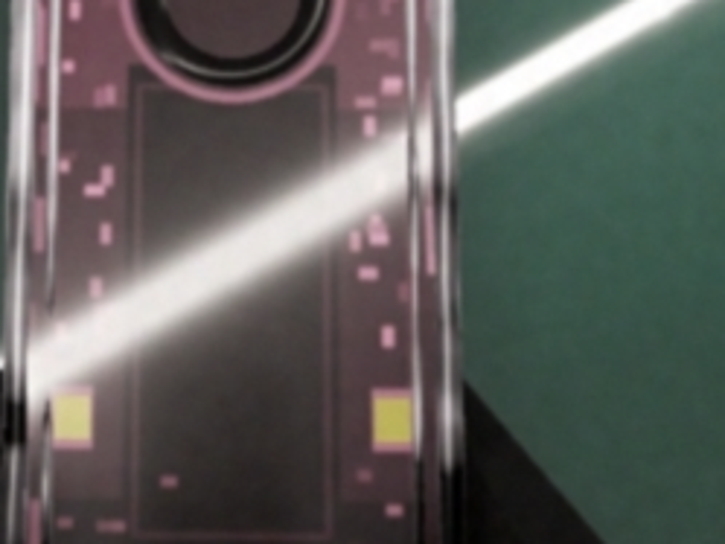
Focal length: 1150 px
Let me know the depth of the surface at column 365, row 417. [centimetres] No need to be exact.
That's 10 cm.
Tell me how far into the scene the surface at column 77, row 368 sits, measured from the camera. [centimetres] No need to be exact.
Looks like 10 cm.
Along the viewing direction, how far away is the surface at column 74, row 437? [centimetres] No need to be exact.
I'd say 10 cm.
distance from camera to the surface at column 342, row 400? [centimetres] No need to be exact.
It's 10 cm away.
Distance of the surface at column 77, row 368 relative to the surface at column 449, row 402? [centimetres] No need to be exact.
Just about 3 cm.
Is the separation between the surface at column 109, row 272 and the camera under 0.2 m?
Yes
